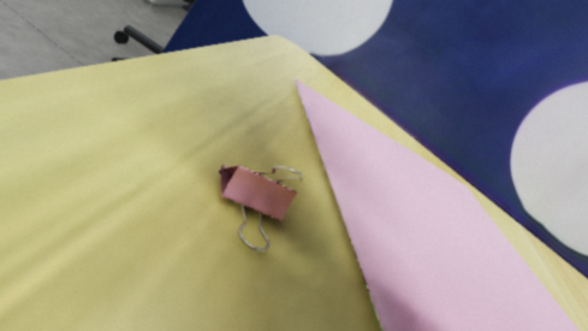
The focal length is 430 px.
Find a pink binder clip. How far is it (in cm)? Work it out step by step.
Position in the image: (238, 178)
Endpoints: (221, 181), (283, 215)
Apparent size = sqrt((283 - 221)^2 + (215 - 181)^2) = 71 px
Real size ≈ 2.6 cm
Depth = focal length * real size / apparent size = 430 * 2.6 / 71 = 15.7 cm
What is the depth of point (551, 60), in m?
0.432
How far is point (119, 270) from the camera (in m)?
0.102
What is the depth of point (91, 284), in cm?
9.4
